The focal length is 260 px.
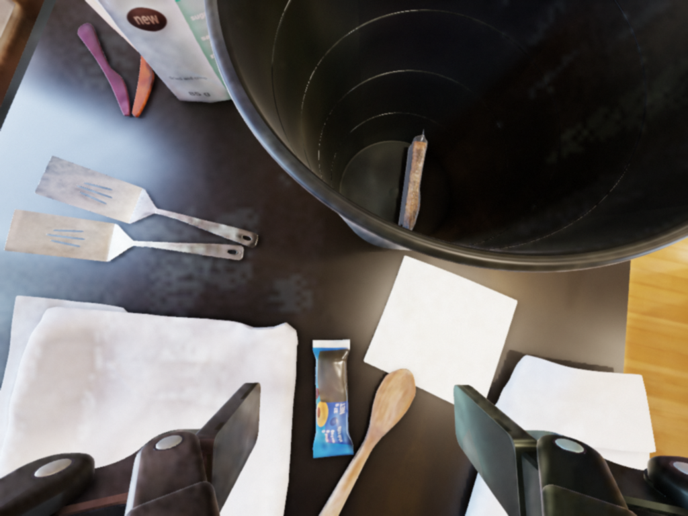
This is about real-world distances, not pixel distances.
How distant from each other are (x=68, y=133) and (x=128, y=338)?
327mm

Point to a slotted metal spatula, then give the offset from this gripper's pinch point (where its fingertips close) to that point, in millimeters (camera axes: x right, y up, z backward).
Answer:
(61, 177), offset (-371, 165, -231)

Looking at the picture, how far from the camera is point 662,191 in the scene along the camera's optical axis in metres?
0.130

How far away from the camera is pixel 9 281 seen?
0.366 m

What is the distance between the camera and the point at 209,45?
1.045 feet

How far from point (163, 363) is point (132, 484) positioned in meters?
0.356

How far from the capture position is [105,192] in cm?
36.2

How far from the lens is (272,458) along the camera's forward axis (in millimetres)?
322

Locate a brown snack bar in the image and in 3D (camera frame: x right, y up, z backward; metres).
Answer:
(412, 179), at (0.090, 0.104, -0.348)

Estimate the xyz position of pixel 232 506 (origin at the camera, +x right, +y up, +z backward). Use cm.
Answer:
(-13.4, -30.0, -31.6)

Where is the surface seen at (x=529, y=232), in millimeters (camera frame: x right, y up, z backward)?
(126, 17, -179)

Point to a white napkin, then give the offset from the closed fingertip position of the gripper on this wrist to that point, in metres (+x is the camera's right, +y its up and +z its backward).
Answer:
(455,344), offset (0.147, -0.057, -0.247)

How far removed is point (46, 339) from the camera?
315mm

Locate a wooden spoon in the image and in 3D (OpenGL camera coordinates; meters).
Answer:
[388, 406], at (0.057, -0.194, -0.343)

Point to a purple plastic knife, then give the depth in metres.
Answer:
(93,42), 0.411 metres

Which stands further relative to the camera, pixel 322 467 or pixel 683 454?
pixel 683 454

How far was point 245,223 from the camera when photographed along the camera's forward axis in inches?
14.96

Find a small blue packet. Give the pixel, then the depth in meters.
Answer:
[333,414], 0.329 meters

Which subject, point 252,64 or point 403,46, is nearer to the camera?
point 252,64

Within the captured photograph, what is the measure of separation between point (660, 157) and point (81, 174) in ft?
1.860

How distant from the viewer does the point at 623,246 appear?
10.1 centimetres

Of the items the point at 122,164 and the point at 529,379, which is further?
the point at 122,164

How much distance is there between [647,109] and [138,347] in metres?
0.534
